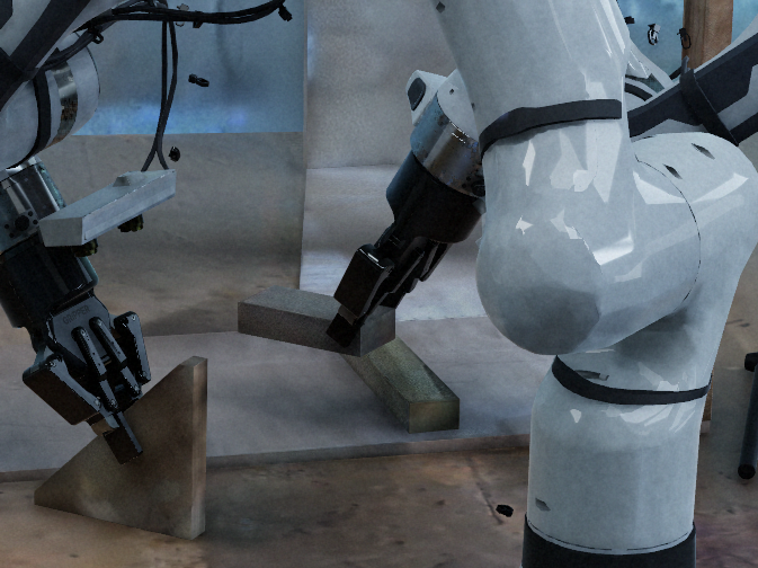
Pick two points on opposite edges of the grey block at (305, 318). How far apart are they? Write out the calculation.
Actual size ≈ 13.0 cm
Edges: (237, 305), (395, 336)
Size in pixels = √((395 - 237)² + (336 - 305)²) = 161 px
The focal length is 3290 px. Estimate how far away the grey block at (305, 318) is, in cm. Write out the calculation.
Distance = focal length · actual size / size in pixels = 3290 · 13.0 / 161 = 265.7 cm
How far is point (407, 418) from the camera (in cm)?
268.3
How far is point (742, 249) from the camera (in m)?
2.14
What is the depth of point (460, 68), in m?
2.09
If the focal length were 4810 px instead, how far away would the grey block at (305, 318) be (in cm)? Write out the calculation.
Distance = focal length · actual size / size in pixels = 4810 · 13.0 / 161 = 388.4 cm
